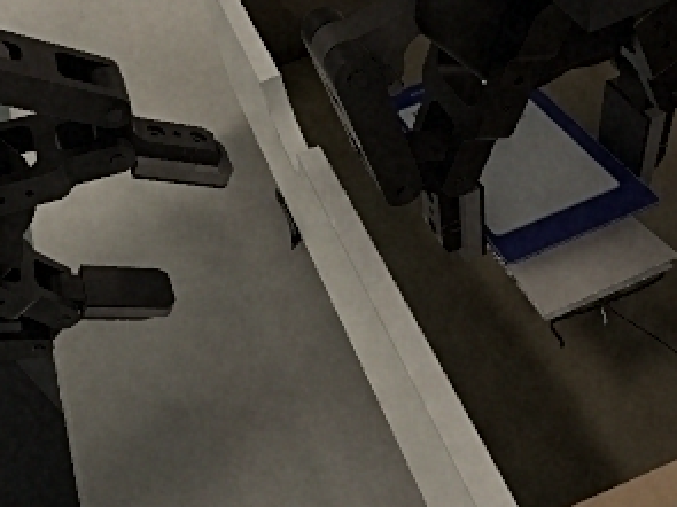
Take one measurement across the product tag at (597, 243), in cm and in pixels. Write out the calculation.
Physical span ≈ 5.6 cm
Edges: (525, 296), (660, 197)
Span in the image = √((660 - 525)² + (296 - 197)²) = 167 px
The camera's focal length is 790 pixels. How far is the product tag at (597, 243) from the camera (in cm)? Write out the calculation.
Depth = focal length × physical span / span in the image = 790 × 5.6 / 167 = 26.5 cm
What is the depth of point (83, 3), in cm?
63.7
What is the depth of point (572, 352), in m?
0.28
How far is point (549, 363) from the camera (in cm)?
28.1
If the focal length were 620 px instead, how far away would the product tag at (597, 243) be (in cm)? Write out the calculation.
Depth = focal length × physical span / span in the image = 620 × 5.6 / 167 = 20.8 cm
